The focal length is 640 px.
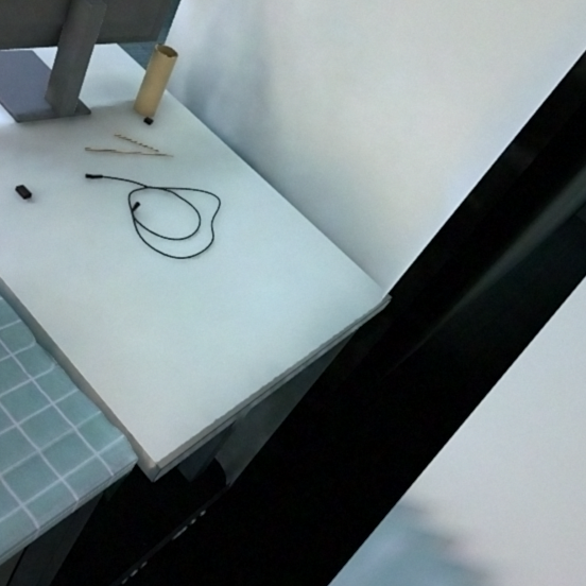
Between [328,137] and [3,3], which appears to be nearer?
[3,3]

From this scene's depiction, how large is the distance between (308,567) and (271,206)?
923 mm

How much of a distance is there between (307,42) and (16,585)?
3.682 feet

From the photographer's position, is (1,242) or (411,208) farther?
(411,208)

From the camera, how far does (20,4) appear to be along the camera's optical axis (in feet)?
2.998

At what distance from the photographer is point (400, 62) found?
107.5 cm

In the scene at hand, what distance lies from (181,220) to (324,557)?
1.012 metres

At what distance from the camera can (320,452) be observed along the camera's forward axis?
6.157 ft

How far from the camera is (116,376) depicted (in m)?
0.798

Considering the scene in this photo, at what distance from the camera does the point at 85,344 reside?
2.649 ft

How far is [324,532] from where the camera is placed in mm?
1706

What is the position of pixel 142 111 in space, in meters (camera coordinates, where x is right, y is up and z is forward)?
(-0.293, 0.353, 1.224)

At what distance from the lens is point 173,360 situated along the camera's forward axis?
858 millimetres

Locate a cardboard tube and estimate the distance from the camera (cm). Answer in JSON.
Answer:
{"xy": [158, 67], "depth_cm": 116.3}

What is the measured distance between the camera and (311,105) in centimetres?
120.1

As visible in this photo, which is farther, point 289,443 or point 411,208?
point 289,443

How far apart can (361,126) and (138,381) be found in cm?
62.5

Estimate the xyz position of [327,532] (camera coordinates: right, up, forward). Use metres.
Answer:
(0.087, -0.615, 1.710)
